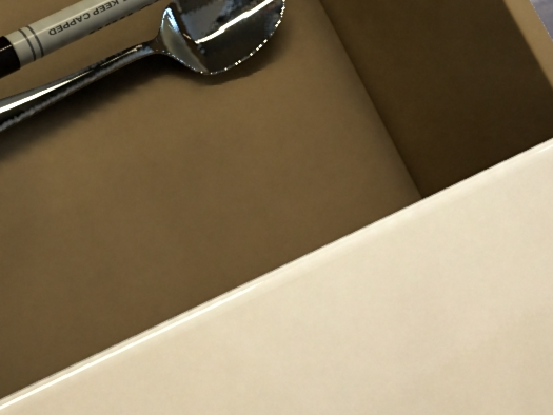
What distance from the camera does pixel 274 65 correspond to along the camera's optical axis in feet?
1.188

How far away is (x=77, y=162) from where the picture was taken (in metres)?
0.328

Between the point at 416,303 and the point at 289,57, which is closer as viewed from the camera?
the point at 416,303

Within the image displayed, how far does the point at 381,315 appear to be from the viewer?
16.1 centimetres

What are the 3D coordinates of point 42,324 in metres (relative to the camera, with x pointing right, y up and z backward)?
(-0.082, -0.041, -0.311)

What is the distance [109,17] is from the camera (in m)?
0.303

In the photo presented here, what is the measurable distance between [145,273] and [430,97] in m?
0.125

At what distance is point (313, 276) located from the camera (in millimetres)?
159

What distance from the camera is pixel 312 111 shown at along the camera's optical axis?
0.363 m

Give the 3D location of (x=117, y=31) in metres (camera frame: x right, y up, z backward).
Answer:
(-0.063, 0.070, -0.345)

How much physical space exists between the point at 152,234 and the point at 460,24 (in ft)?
0.440

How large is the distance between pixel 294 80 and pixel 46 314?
0.136m

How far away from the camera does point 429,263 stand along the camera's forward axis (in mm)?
167

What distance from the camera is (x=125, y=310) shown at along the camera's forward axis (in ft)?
1.052
